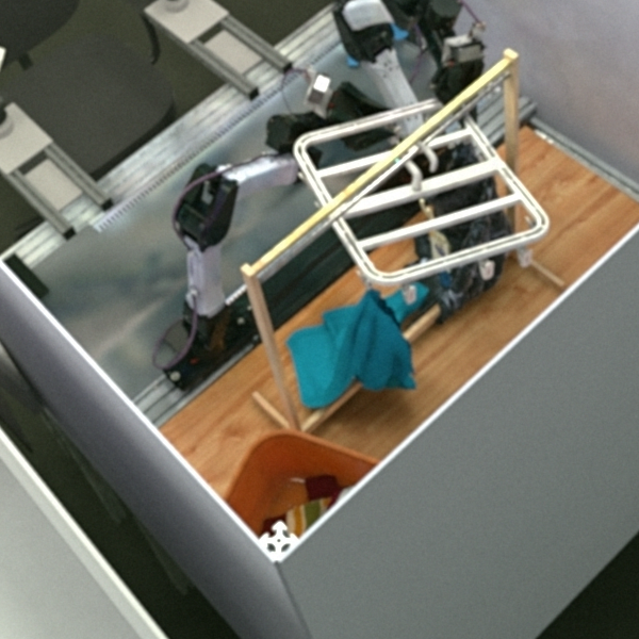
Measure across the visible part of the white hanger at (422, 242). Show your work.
Actual size ≈ 33.0 cm
Edges: (365, 287), (512, 173)
Apparent size = √((512 − 365)² + (287 − 173)²) = 186 px
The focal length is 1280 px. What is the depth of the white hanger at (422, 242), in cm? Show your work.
Depth = focal length × actual size / apparent size = 1280 × 33.0 / 186 = 227.1 cm
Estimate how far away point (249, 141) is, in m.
2.960
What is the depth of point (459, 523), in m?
1.650
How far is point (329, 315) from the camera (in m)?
2.600
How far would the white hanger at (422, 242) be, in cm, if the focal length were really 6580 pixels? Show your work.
Depth = focal length × actual size / apparent size = 6580 × 33.0 / 186 = 1167.4 cm
